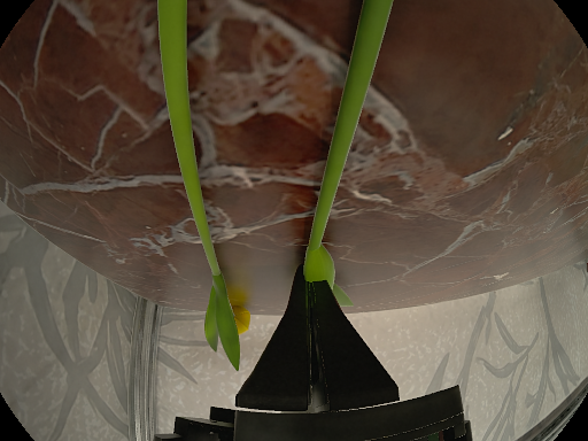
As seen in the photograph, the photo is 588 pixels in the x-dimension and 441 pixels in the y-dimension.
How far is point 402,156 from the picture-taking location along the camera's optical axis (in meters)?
0.057

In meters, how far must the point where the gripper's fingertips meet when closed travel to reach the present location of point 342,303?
0.060

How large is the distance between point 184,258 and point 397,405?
4.71 inches

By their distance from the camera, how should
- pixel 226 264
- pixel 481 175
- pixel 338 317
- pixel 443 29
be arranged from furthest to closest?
pixel 226 264 > pixel 338 317 > pixel 481 175 > pixel 443 29

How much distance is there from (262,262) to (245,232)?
1.31 inches

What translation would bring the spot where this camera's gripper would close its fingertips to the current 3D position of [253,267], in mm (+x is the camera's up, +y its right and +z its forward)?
(2, -30, 2)

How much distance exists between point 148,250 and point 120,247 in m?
0.021

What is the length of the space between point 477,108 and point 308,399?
88 mm

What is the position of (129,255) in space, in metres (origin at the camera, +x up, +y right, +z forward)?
(-0.022, -0.102, 0.119)

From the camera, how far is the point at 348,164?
0.060 metres

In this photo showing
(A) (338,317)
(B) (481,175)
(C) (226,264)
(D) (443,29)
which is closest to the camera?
(D) (443,29)

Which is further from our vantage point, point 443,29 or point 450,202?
point 450,202

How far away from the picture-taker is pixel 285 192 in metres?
0.071

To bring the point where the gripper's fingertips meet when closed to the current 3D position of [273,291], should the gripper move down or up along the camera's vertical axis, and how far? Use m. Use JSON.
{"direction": "down", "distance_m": 0.026}

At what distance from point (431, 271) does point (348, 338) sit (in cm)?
10.9

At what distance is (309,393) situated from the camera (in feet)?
0.176

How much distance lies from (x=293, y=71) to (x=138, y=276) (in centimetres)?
18.8

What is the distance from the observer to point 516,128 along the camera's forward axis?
0.042 metres

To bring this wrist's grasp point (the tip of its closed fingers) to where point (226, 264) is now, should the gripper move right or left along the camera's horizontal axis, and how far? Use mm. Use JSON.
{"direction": "left", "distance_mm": 44}

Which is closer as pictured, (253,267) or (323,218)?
(323,218)

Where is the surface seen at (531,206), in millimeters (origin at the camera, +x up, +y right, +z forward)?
(7, 119, 74)

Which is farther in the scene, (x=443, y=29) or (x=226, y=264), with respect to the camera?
(x=226, y=264)

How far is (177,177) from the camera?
63mm

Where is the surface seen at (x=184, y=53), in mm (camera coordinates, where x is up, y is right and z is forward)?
(27, -17, 28)

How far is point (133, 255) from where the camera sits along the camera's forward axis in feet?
0.390

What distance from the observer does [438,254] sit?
0.389ft

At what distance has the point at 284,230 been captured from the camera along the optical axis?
91 millimetres
